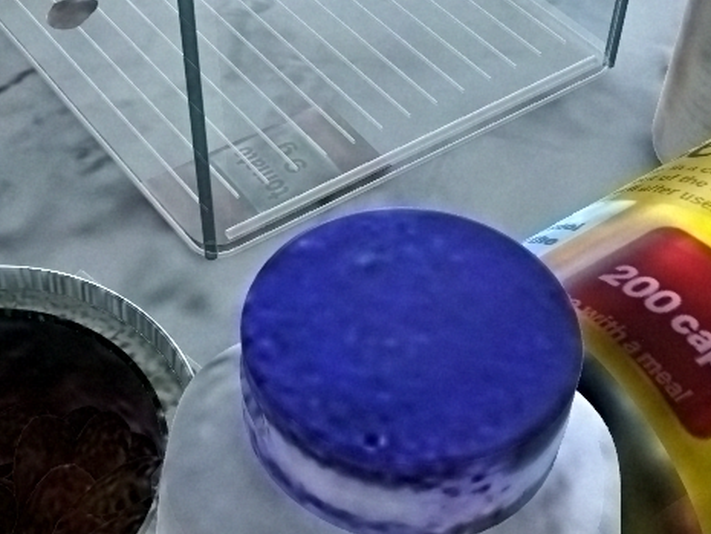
What is the direct line distance between point column 650, row 222 and point column 464, row 173 (inches)? Leave out the unit. 4.9
depth from camera for point column 89, row 244
[inches] Leave out the unit. 13.4
Distance to point column 650, row 222 exceeds distance to point column 626, row 522 by how much (inches)? Leave out the unit. 1.3
So how much further back is point column 139, row 432 than point column 560, row 271, then (inches)? Leave out the unit. 1.7
